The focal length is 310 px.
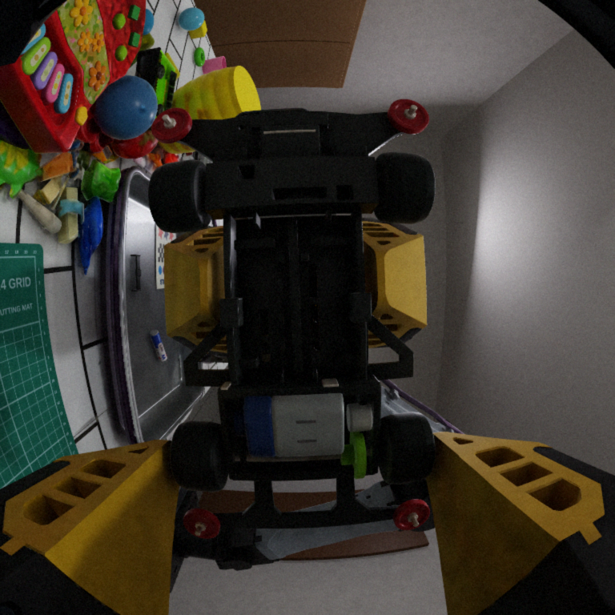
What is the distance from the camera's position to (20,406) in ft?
0.466

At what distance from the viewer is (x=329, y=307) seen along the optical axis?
9.0 centimetres

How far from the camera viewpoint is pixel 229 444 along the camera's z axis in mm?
81

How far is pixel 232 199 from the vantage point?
0.244ft

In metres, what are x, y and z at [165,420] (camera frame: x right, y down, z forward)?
(-0.185, 0.146, 0.350)

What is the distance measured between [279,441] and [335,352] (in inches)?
1.22

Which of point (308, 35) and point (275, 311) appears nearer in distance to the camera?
point (275, 311)

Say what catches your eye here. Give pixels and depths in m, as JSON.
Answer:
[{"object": "black toy car chassis", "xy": [314, 436], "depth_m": 0.077}, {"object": "beige toy peg", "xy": [38, 213], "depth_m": 0.159}, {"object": "pale yellow toy", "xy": [47, 195], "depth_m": 0.164}]

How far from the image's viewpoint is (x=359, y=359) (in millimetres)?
84

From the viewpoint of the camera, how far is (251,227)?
88mm

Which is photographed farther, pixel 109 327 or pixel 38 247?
pixel 109 327

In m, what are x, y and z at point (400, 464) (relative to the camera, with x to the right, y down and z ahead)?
(0.026, 0.044, 0.075)

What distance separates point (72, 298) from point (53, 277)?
0.032 meters

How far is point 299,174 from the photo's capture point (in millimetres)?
74

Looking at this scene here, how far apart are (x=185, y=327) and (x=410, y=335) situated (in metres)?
0.085

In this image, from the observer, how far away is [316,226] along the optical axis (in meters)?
0.088

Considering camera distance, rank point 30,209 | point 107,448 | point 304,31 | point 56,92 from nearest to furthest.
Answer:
point 56,92 → point 30,209 → point 107,448 → point 304,31

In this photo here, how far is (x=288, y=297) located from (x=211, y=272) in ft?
0.077
